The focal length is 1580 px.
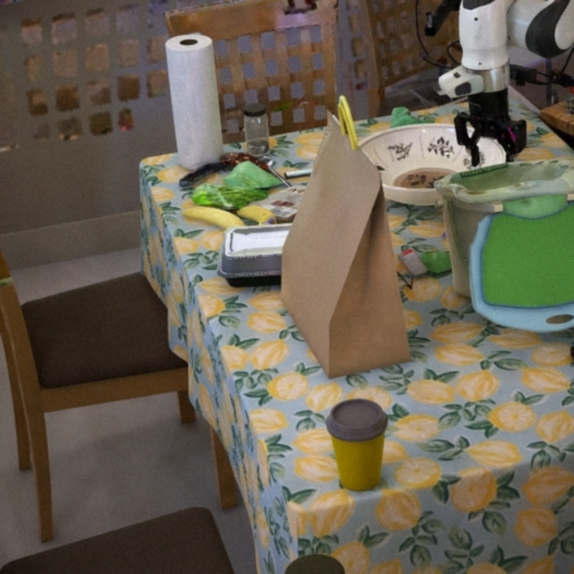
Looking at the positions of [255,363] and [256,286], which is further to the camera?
[256,286]

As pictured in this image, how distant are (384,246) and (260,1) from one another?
55.11 inches

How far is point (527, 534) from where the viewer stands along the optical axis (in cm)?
250.8

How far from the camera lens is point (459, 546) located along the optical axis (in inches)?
98.40

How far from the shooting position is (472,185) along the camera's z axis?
9.481 feet

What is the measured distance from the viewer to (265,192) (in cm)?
331.2

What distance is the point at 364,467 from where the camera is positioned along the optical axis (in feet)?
7.838

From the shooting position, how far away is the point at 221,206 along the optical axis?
3256 millimetres

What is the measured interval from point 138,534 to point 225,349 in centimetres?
37.5

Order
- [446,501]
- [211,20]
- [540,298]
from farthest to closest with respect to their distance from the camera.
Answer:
1. [211,20]
2. [540,298]
3. [446,501]

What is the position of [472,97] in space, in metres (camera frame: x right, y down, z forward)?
(0.347, -0.356, 2.955)

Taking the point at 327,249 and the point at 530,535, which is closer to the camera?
the point at 530,535

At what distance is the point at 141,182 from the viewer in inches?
138.64

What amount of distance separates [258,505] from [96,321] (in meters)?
1.000

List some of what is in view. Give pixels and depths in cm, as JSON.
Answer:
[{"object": "brown container", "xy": [330, 227], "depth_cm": 270.9}, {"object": "yellow coffee cup", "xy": [364, 445], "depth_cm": 236.2}, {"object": "paper towel roll", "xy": [195, 138], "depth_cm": 342.5}]

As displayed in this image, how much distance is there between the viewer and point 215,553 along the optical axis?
2795 millimetres

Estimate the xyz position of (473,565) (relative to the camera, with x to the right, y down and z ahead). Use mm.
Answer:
(299, 445, 2521)

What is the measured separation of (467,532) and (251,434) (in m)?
0.399
